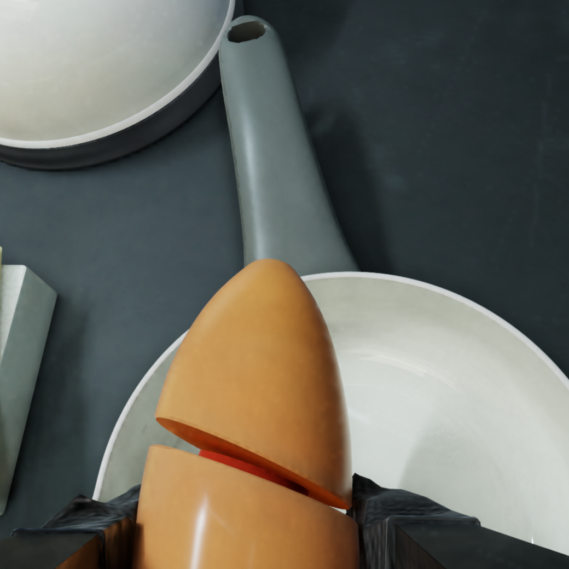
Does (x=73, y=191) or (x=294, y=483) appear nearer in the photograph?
(x=294, y=483)

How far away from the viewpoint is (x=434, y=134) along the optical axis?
0.218m

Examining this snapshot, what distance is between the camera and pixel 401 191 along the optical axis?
0.211 metres

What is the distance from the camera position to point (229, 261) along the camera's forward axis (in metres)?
0.209

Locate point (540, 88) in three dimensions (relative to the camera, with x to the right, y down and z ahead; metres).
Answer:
(0.087, -0.067, 0.220)

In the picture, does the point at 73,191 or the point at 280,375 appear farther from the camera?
the point at 73,191

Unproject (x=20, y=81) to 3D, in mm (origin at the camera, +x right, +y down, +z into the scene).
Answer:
(-84, -64, 201)

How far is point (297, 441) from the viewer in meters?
0.096

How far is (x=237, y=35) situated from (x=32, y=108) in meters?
0.072

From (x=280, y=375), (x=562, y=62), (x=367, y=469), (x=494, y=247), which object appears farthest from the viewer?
(x=562, y=62)

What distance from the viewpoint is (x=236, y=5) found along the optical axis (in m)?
0.240

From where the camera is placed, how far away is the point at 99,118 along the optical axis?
215 millimetres

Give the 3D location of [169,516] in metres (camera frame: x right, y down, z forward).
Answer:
(-0.016, 0.032, 0.091)

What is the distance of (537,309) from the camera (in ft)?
0.622

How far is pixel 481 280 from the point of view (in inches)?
7.70

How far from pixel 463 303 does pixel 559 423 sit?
37 millimetres

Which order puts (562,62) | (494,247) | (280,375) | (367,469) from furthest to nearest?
(562,62), (494,247), (367,469), (280,375)

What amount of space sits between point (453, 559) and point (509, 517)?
0.340ft

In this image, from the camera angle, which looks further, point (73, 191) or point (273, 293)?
point (73, 191)

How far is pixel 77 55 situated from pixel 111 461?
12.4 centimetres

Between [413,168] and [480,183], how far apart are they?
0.072ft

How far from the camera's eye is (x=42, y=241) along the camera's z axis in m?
0.222

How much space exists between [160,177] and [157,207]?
12 mm
